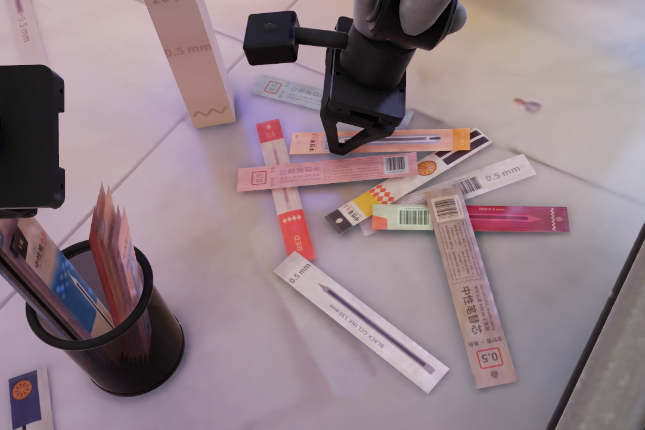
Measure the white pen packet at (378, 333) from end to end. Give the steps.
Physical size ≈ 17.3 cm
Opposite edges: (285, 259), (438, 381)
Size in the image = √((438 − 285)² + (381 − 259)²) = 196 px
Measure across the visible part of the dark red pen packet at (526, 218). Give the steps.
Physical size ≈ 8.8 cm
Opposite edges: (469, 218), (568, 219)
Size in the image = √((568 − 469)² + (219 − 218)²) = 99 px
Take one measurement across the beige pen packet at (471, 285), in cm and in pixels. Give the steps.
Physical size ≈ 3.4 cm
Opposite edges: (450, 292), (488, 281)
Size in the image = √((488 − 450)² + (292 − 281)²) = 40 px
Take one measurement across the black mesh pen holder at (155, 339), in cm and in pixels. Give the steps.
Physical size ≈ 7.9 cm
Opposite edges: (69, 356), (167, 305)
Size in the image = √((167 − 69)² + (356 − 305)²) = 110 px
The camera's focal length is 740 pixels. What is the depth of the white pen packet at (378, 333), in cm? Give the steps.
Depth = focal length × physical size ÷ size in the image = 740 × 17.3 ÷ 196 = 65.3 cm
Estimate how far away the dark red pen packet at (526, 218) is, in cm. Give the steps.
Depth = focal length × physical size ÷ size in the image = 740 × 8.8 ÷ 99 = 65.8 cm
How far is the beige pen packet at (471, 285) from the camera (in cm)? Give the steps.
Depth = focal length × physical size ÷ size in the image = 740 × 3.4 ÷ 40 = 62.9 cm
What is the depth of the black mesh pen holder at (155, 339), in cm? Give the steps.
Depth = focal length × physical size ÷ size in the image = 740 × 7.9 ÷ 110 = 53.1 cm
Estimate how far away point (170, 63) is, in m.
0.679
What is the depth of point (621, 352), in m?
0.400
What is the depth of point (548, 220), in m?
0.662
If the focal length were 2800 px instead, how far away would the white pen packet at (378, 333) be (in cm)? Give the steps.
Depth = focal length × physical size ÷ size in the image = 2800 × 17.3 ÷ 196 = 247.1 cm
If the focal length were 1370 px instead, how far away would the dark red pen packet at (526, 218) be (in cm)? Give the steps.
Depth = focal length × physical size ÷ size in the image = 1370 × 8.8 ÷ 99 = 121.8 cm
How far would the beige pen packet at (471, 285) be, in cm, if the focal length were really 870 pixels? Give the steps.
Depth = focal length × physical size ÷ size in the image = 870 × 3.4 ÷ 40 = 74.0 cm
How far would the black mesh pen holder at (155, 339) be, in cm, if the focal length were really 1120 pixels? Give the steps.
Depth = focal length × physical size ÷ size in the image = 1120 × 7.9 ÷ 110 = 80.4 cm
